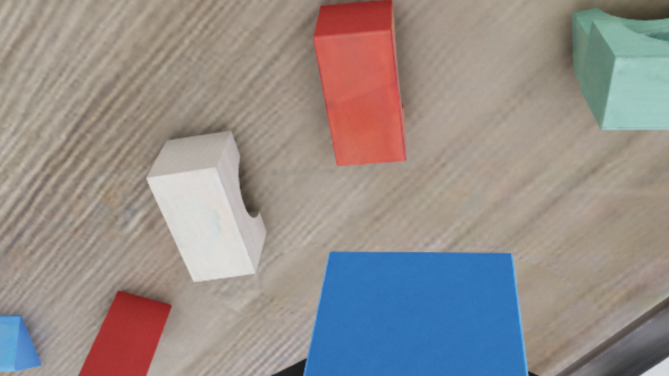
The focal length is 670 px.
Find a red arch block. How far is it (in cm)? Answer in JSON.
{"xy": [369, 106], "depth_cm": 26.5}
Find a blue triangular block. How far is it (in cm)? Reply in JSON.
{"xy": [11, 334], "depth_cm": 35.2}
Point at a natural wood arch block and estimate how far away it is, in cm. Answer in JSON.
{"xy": [212, 240], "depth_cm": 29.8}
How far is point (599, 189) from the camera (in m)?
0.33
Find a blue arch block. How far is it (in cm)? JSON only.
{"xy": [408, 347], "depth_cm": 9.0}
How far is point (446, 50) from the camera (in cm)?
28.7
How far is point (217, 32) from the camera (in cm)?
27.8
